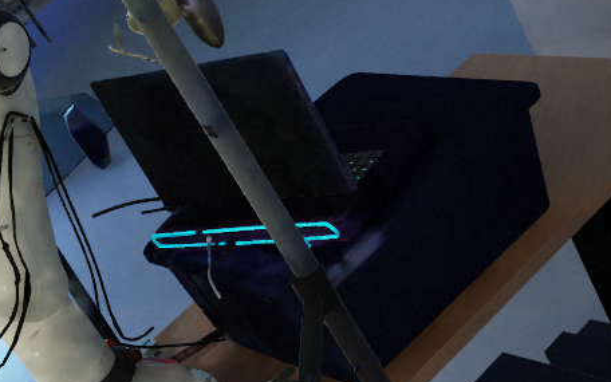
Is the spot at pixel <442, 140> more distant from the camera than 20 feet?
No.

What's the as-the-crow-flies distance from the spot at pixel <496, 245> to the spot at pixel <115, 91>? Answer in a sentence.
The distance of the spot at pixel <496, 245> from the spot at pixel <115, 91> is about 2.0 feet.

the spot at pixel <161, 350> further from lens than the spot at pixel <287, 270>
Yes.

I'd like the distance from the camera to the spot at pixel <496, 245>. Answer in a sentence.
The spot at pixel <496, 245> is at a depth of 7.1 feet.

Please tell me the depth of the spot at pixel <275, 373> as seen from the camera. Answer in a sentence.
The spot at pixel <275, 373> appears at a camera distance of 7.2 feet.

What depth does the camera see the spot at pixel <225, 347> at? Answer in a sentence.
The scene depth at the spot at pixel <225, 347> is 7.6 feet.

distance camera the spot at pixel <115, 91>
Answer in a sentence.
The camera is separated from the spot at pixel <115, 91> by 7.0 feet.

